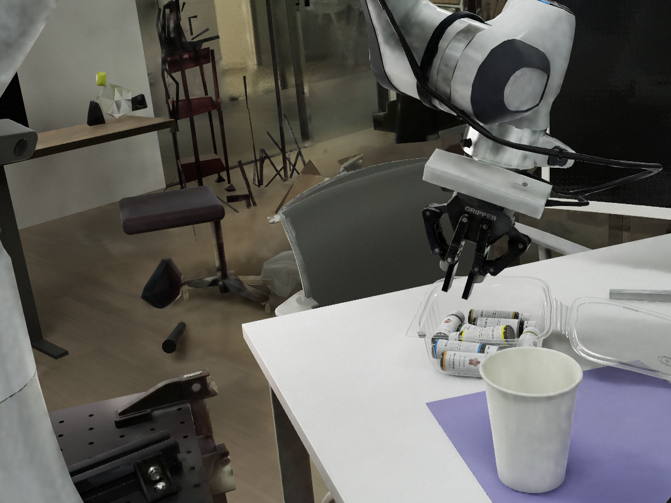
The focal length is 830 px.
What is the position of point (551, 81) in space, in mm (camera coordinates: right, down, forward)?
(230, -181, 876)

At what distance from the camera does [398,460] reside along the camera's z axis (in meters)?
0.798

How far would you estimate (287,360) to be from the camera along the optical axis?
1.029 m

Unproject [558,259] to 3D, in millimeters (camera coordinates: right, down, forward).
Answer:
(346, 12, 1277)

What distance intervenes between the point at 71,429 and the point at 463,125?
7.398ft

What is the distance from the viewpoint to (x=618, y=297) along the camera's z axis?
110.8 centimetres

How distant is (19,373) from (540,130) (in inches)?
23.65

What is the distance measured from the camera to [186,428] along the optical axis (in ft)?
2.702

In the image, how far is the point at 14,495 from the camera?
53.8 cm

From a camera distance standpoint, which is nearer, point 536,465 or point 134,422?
point 536,465

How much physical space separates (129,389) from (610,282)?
71.51 inches

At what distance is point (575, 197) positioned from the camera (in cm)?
117.2

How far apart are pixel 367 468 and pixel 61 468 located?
0.307 m

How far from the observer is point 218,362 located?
2734mm

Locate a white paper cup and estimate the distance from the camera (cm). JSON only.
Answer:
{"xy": [546, 395], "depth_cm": 67.4}

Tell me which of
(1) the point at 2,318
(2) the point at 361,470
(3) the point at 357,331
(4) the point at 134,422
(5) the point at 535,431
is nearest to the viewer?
(1) the point at 2,318

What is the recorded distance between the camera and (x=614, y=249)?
4.245 ft

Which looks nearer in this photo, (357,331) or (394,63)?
(394,63)
